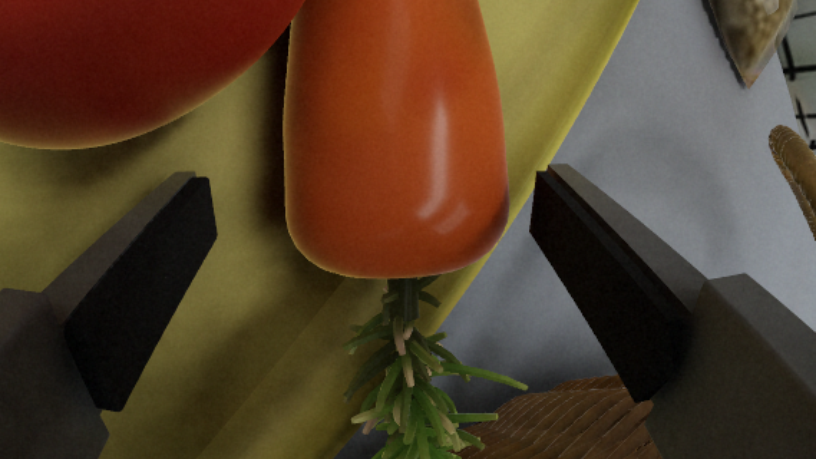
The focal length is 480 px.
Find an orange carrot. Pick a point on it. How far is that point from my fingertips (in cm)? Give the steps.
Where the fingertips would meet: pixel (372, 205), depth ≈ 8.4 cm
Orange carrot: pixel (350, 139), depth ≈ 7.4 cm
Forward = object depth − fingertip depth = 7.4 − 8.4 = -1.0 cm
Right of the fingertips ≈ -0.4 cm
Down from the fingertips ≈ -1.1 cm
Straight-line distance = √(forward² + right² + down²) = √((-1.0)² + (-0.4)² + (-1.1)²) = 1.5 cm
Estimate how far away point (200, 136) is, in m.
0.100
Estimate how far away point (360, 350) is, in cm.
10.8
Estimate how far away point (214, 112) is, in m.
0.101
